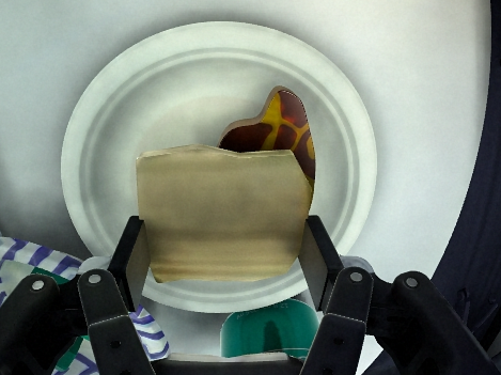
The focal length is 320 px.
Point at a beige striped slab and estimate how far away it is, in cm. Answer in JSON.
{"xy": [214, 217], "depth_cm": 12.4}
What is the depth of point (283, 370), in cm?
6.2
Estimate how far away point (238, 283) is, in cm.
16.8
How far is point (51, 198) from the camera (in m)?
0.157
